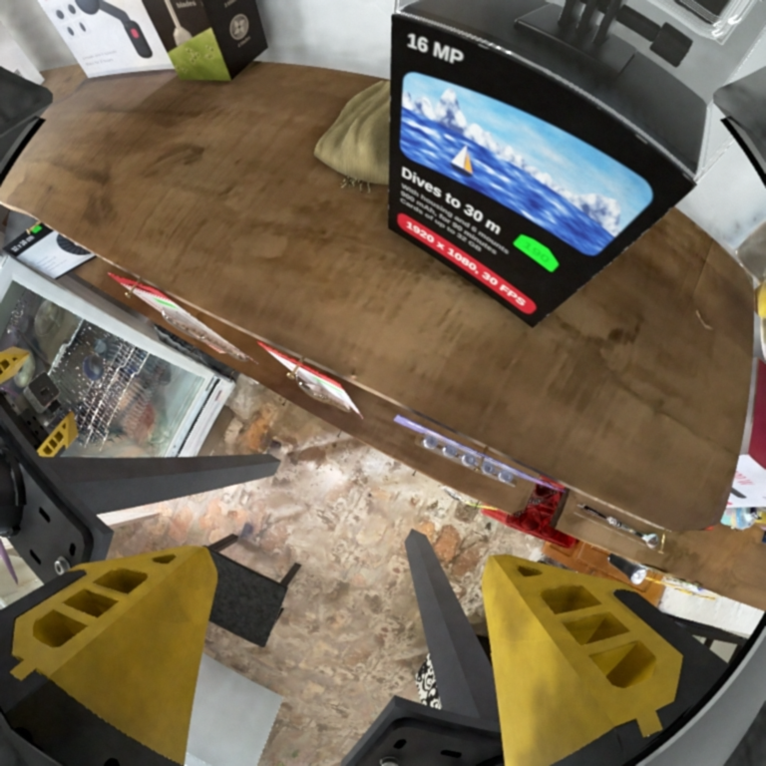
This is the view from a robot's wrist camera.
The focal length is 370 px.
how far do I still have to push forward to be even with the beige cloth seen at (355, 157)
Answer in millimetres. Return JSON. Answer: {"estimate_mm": 166}
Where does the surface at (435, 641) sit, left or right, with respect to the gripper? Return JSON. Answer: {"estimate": "right"}
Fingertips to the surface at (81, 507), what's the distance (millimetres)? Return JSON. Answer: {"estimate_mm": 222}
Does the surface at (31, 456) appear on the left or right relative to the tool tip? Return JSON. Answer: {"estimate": "left"}
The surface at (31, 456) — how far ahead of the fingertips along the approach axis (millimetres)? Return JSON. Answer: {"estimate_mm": 89}
